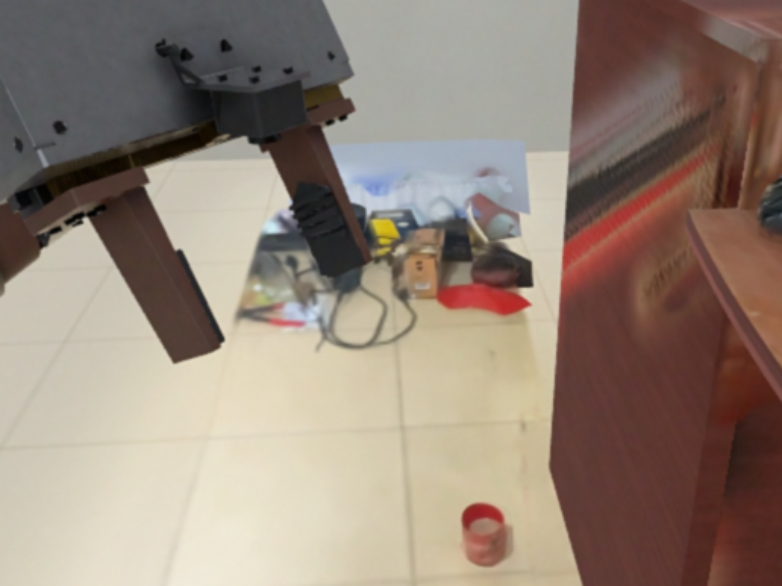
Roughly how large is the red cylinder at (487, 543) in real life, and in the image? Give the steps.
Actual size ≈ 11.2 cm
Opposite edges: (487, 501), (487, 567)
Size in the image = 567 - 501 = 66 px
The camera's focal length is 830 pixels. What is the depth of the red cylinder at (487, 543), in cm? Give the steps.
Distance from the camera = focal length × actual size / size in the image = 830 × 11.2 / 66 = 140.8 cm
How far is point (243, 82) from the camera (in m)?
0.280
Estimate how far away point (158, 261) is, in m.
0.277
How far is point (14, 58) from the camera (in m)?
0.251
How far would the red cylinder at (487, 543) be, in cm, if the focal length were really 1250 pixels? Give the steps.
Distance from the camera = focal length × actual size / size in the image = 1250 × 11.2 / 66 = 212.1 cm
